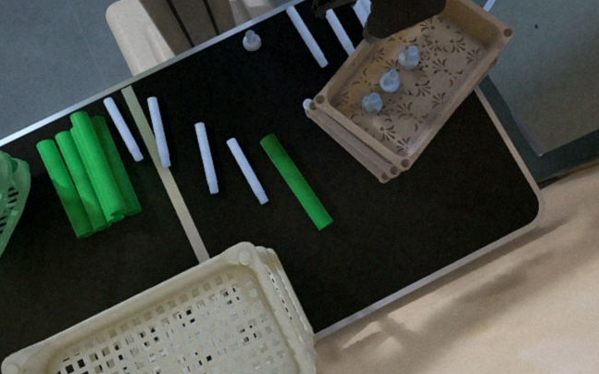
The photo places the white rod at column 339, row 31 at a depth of 83.4 cm.
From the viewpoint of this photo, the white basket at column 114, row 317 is 44.7 cm away.
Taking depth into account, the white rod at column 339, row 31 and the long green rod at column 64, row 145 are 56.2 cm apart.
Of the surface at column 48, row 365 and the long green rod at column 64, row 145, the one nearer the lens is the surface at column 48, row 365.
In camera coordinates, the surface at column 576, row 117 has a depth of 131.3 cm.
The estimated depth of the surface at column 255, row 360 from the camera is 44.5 cm.
